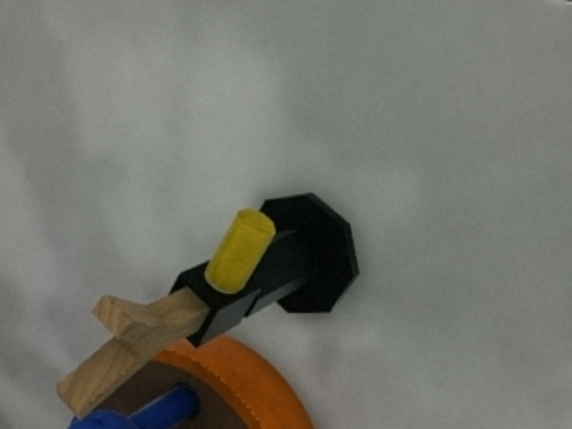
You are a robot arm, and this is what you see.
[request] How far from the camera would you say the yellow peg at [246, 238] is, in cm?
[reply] 26.2 centimeters
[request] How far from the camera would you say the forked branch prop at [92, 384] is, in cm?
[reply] 24.6 centimeters
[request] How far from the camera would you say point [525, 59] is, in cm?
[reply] 27.0 centimeters
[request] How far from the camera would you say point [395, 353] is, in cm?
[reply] 32.6 centimeters
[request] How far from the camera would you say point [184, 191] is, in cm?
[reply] 36.9 centimeters
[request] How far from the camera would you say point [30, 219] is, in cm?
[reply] 43.6 centimeters
